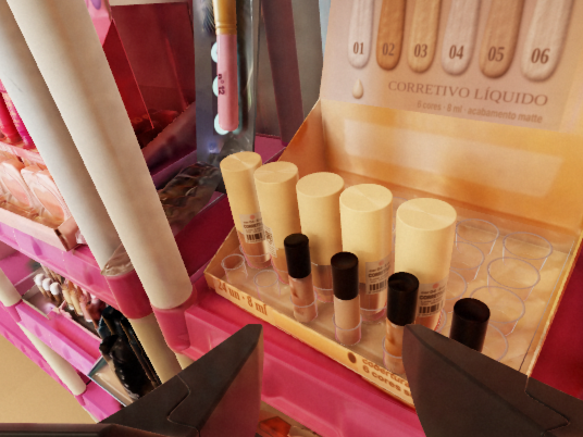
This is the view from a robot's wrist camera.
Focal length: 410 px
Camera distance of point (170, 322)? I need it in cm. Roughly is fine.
~29 cm

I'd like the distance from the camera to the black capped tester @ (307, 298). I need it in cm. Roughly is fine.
~25 cm

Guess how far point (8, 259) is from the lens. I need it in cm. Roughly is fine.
~92 cm

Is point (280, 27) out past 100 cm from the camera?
no

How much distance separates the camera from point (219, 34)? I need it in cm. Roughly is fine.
~36 cm

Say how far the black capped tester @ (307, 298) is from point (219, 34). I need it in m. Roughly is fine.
~0.25 m

